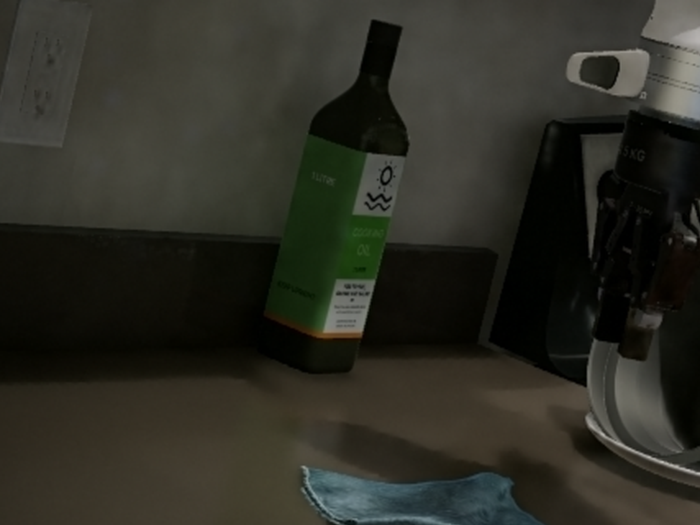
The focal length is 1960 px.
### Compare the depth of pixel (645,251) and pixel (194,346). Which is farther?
pixel (194,346)

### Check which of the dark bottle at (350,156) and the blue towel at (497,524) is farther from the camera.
the dark bottle

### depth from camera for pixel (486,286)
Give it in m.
approx. 2.10 m

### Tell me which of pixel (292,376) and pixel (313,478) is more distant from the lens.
pixel (292,376)

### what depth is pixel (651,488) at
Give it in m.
approx. 1.68 m

